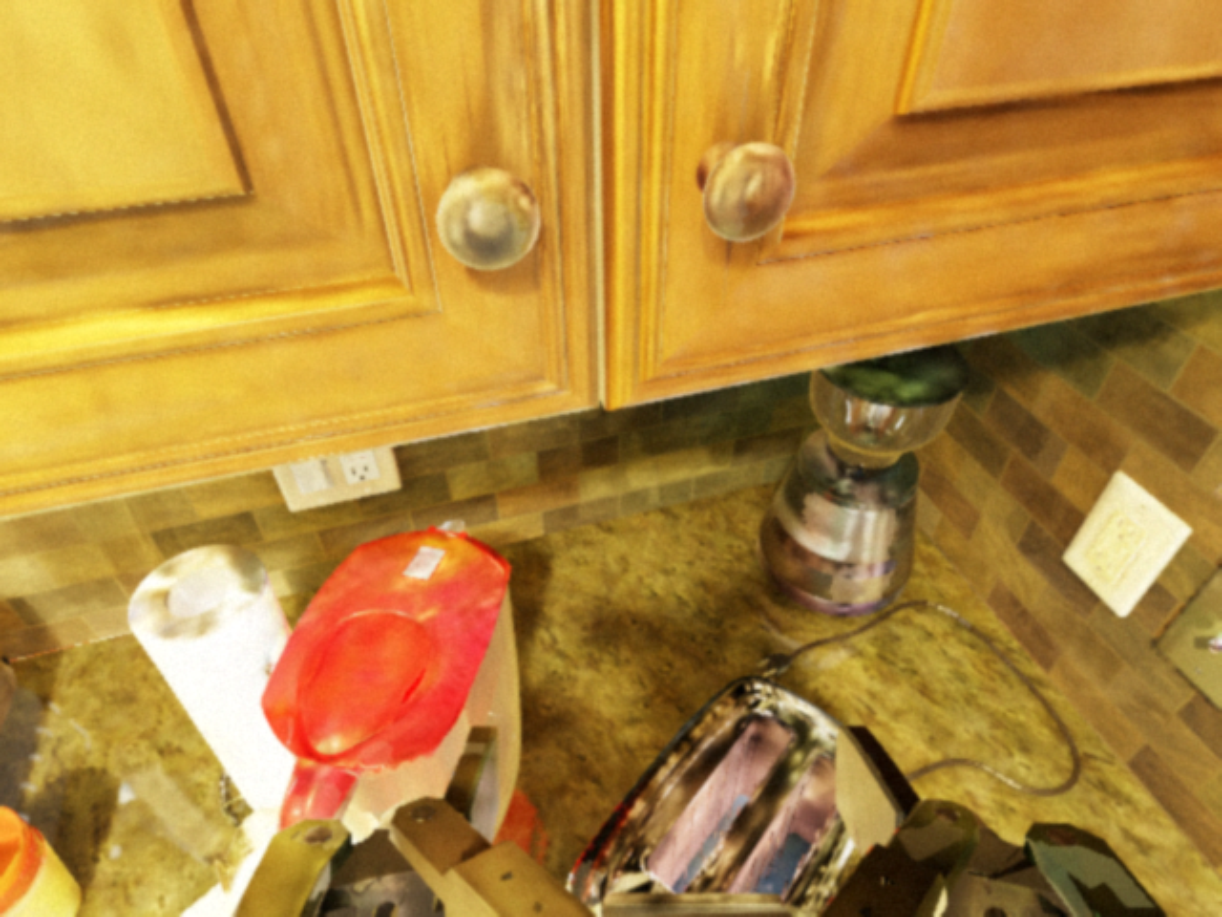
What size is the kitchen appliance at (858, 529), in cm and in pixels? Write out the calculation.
Physical size ≈ 16.3 cm
Edge pixels: (767, 506), (914, 544)
Apparent size = √((914 - 767)² + (544 - 506)²) = 152 px
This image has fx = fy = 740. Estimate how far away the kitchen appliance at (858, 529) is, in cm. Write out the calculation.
Distance from the camera = focal length × physical size / apparent size = 740 × 16.3 / 152 = 79.4 cm
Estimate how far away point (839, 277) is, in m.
0.281
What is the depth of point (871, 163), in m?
0.265
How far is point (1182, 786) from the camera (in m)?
0.649
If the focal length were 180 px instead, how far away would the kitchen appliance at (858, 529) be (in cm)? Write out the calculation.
Distance from the camera = focal length × physical size / apparent size = 180 × 16.3 / 152 = 19.3 cm
